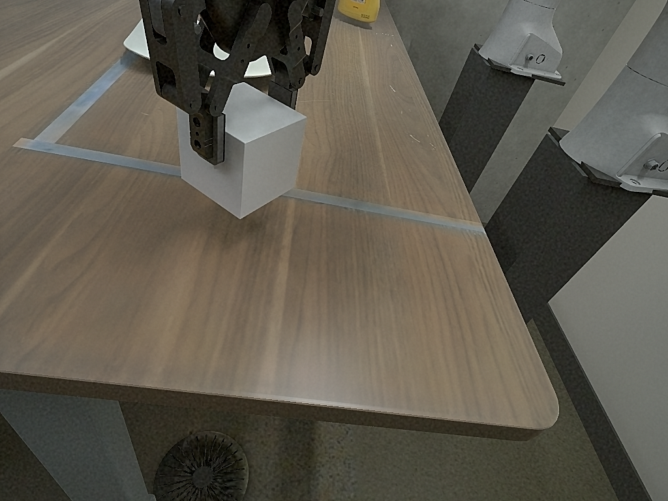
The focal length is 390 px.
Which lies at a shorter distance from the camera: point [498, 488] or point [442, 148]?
Point [442, 148].
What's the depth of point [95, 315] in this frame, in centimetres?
About 25.7 cm.
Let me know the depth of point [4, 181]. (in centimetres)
About 32.4 cm.
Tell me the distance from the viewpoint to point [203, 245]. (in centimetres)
About 32.3 cm.
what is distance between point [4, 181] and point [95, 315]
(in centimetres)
About 16.9 cm.
